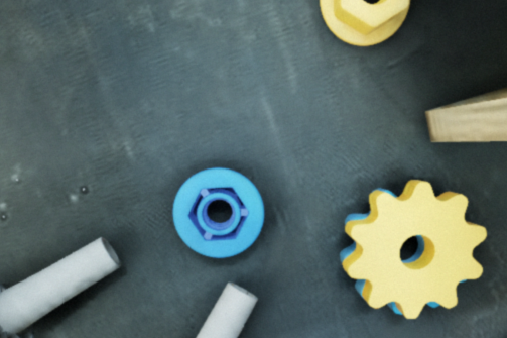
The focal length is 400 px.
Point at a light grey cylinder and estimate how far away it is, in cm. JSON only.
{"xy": [2, 317], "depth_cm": 14.4}
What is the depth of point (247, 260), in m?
0.168
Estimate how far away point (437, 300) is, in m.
0.155
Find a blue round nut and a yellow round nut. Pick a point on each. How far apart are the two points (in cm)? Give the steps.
Blue round nut: pixel (241, 222), depth ≈ 15.9 cm
Yellow round nut: pixel (364, 28), depth ≈ 14.4 cm
Difference across the image ≈ 8.3 cm
Depth difference = 15.9 - 14.4 = 1.5 cm
Distance = √(difference across the image² + depth difference²) = √(8.3² + 1.5²) = 8.4 cm
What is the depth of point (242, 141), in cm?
15.9
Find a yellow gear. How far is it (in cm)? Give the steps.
Pixel: (405, 280)
Edges: (406, 317), (421, 180)
Apparent size = √((421 - 406)² + (317 - 180)²) = 138 px
Real size ≈ 5.3 cm
Depth = focal length × real size / apparent size = 400 × 5.3 / 138 = 15.4 cm
